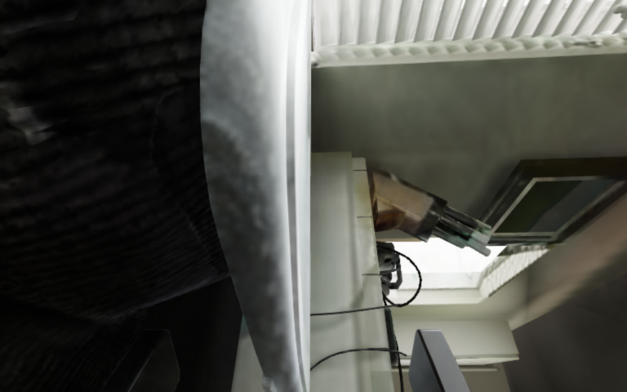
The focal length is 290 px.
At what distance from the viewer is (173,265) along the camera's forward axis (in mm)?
268

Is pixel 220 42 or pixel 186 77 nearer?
pixel 220 42

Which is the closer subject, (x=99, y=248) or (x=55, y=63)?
(x=55, y=63)

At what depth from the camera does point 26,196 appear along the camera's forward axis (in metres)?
0.15

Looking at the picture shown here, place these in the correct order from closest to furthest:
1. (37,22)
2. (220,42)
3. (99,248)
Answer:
(220,42)
(37,22)
(99,248)

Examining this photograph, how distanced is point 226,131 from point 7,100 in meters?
0.15

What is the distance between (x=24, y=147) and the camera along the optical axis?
0.14 meters

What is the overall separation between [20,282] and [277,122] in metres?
0.23

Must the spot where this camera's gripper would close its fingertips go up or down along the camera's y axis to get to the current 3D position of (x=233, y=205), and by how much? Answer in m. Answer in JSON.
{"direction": "up", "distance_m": 0.042}

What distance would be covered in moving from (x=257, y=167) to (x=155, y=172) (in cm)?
14.1

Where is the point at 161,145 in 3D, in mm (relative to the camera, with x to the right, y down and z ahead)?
(-89, -29, 168)

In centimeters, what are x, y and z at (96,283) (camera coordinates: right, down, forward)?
(-15.9, 6.4, 21.1)

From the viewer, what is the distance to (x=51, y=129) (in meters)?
0.15

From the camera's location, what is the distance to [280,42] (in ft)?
0.23

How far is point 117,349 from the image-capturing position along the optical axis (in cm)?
35.8

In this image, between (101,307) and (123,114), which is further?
(101,307)

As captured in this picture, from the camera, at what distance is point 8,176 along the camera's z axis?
0.458 ft

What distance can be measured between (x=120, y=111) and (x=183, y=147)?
1.42 inches

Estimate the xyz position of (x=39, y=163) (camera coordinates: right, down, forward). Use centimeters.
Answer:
(-14.0, -1.6, 14.7)

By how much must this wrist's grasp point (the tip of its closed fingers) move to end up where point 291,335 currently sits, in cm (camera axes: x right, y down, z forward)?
(-0.3, 2.2, 4.2)

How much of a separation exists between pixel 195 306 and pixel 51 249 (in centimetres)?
39.2

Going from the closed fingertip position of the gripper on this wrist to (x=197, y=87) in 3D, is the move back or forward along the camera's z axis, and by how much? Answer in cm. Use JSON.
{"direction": "forward", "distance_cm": 6.4}

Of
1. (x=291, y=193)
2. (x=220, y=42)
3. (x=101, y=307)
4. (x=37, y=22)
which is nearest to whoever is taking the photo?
(x=220, y=42)

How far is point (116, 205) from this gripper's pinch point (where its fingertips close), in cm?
14.0

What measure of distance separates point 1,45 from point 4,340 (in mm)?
215

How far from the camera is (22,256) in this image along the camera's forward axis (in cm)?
16.6

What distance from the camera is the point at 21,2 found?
12.2 cm
